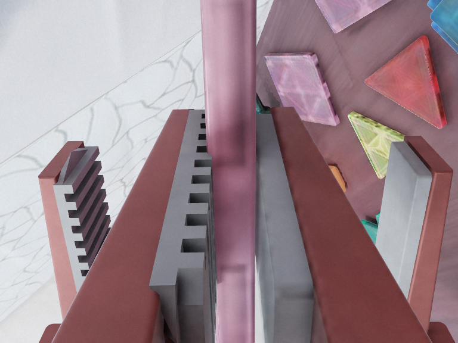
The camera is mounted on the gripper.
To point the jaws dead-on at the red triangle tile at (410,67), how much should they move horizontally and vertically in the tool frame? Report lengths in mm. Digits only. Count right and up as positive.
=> +128, -47
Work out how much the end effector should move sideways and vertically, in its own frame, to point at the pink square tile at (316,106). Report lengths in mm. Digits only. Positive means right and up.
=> +85, -111
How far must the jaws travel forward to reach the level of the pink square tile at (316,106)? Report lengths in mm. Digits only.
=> 353
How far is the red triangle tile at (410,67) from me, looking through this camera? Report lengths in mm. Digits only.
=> 320
